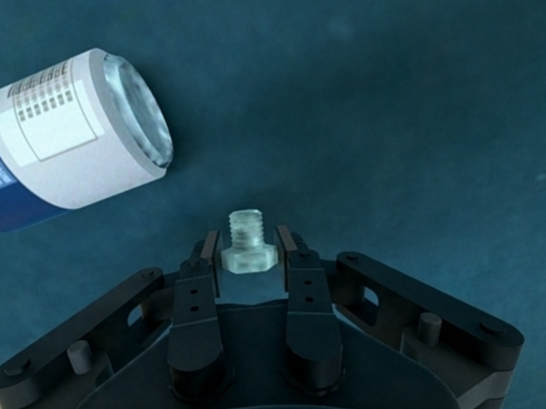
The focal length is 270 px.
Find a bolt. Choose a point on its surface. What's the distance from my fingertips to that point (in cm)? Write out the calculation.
Where the fingertips would meet: at (248, 248), depth ≈ 15.5 cm
Bolt: at (249, 254), depth ≈ 13.7 cm
Ahead = object depth - fingertip depth = 13.7 - 15.5 = -1.8 cm
Right of the fingertips ≈ 0.0 cm
Down from the fingertips ≈ 0.2 cm
Distance = √(ahead² + right² + down²) = √((-1.8)² + 0.0² + 0.2²) = 1.8 cm
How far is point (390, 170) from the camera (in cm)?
18.7
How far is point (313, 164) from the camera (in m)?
0.18
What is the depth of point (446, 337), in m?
0.07
